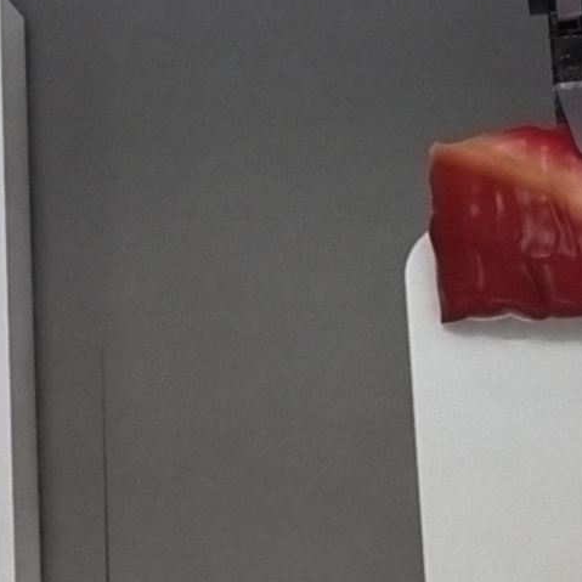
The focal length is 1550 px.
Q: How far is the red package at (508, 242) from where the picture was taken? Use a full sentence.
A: The depth at the red package at (508, 242) is 105 cm.
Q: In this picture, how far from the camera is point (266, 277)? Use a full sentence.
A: Point (266, 277) has a depth from the camera of 194 cm.
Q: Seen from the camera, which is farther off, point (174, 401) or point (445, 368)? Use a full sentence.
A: Of point (174, 401) and point (445, 368), the more distant from the viewpoint is point (174, 401).
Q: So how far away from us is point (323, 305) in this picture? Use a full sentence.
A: The image puts point (323, 305) at a depth of 192 cm.
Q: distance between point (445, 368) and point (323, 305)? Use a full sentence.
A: The distance from point (445, 368) to point (323, 305) is 84 cm.
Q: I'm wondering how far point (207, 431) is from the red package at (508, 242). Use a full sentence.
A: The distance separating the red package at (508, 242) and point (207, 431) is roughly 92 cm.
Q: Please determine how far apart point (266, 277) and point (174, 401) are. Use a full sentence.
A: The actual distance between point (266, 277) and point (174, 401) is close to 19 cm.
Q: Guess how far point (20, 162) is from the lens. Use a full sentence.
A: The image puts point (20, 162) at a depth of 199 cm.
